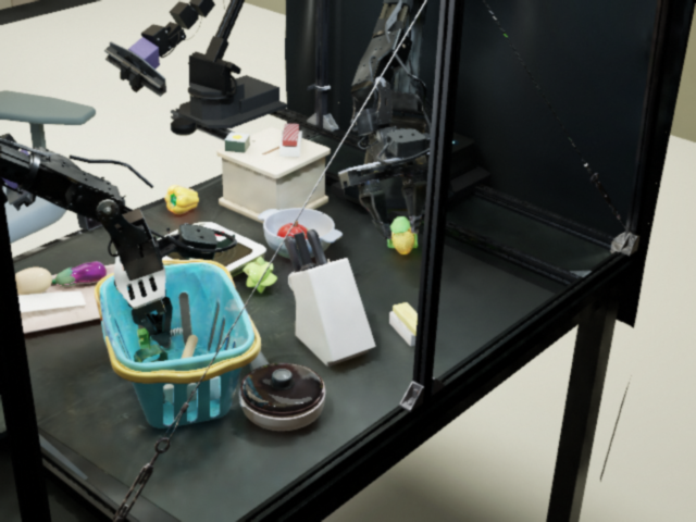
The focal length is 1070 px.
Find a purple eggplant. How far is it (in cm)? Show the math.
Location: (85, 271)
Edge pixels: (55, 277), (106, 270)
Size in pixels = √((106 − 55)² + (277 − 270)²) = 51 px
True size ≈ 8.0 cm
Distance = focal length × true size ÷ size in pixels = 1070 × 8.0 ÷ 51 = 167.8 cm
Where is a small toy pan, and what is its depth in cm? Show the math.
Location: (260, 387)
Edge pixels: (240, 389), (323, 389)
Size in pixels = 323 − 240 = 83 px
True size ≈ 11.2 cm
Distance = focal length × true size ÷ size in pixels = 1070 × 11.2 ÷ 83 = 144.4 cm
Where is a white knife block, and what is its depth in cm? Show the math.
Location: (342, 327)
Edge pixels: (313, 268), (342, 361)
Size in pixels = √((342 − 313)² + (361 − 268)²) = 97 px
True size ≈ 13.9 cm
Distance = focal length × true size ÷ size in pixels = 1070 × 13.9 ÷ 97 = 153.3 cm
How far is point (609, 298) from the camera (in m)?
1.877
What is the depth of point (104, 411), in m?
1.461
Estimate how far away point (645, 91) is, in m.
1.719
